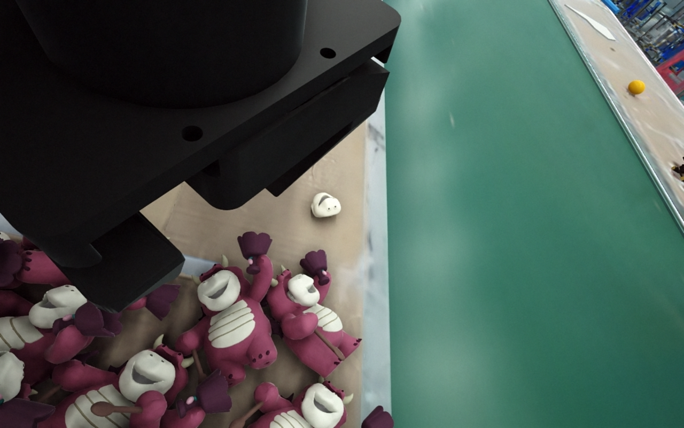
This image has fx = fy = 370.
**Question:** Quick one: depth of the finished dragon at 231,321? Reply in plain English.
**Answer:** Somewhere near 22.1 cm.

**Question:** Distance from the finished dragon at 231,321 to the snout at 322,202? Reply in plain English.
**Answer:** I'd say 13.6 cm.

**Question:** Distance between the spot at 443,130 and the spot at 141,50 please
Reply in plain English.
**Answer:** Just about 48.3 cm.

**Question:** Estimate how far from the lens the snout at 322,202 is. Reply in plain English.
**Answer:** The snout at 322,202 sits about 32.3 cm away.

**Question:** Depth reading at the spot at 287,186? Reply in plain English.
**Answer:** Close to 16.9 cm.

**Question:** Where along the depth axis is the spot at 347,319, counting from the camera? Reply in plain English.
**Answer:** 29.2 cm, roughly.

